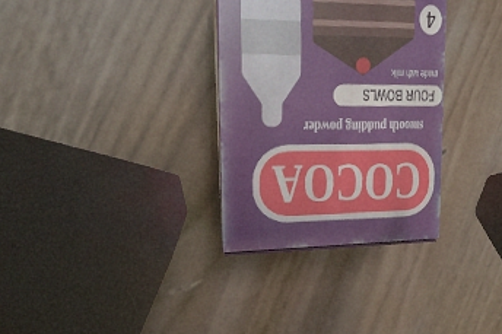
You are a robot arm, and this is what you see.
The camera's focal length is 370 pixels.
### Left/right offset of the purple package at (334, 56) with respect to the end effector, in cm?
right 0.3 cm

### Left/right offset of the point at (253, 204) with respect to the end effector?
(a) left 2.1 cm (b) right 2.1 cm
a

### Left/right offset of the point at (467, 187) with respect to the end effector?
(a) left 7.3 cm (b) right 7.3 cm
b

